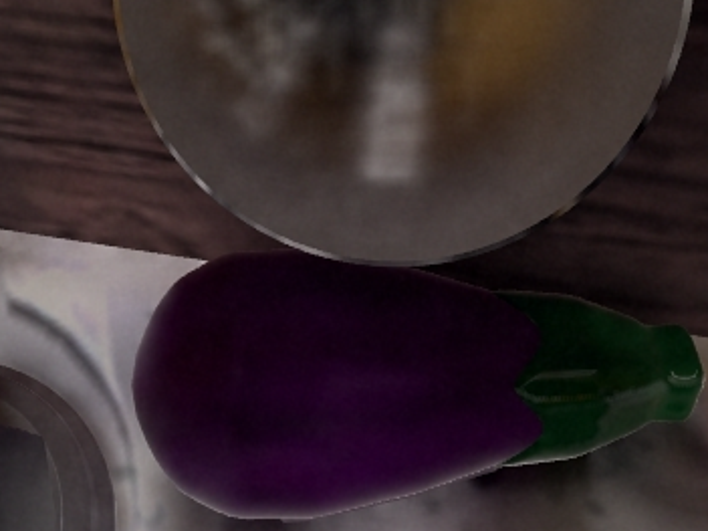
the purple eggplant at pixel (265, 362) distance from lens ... 9.7 cm
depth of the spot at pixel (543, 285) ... 13.2 cm
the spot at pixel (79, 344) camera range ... 13.4 cm
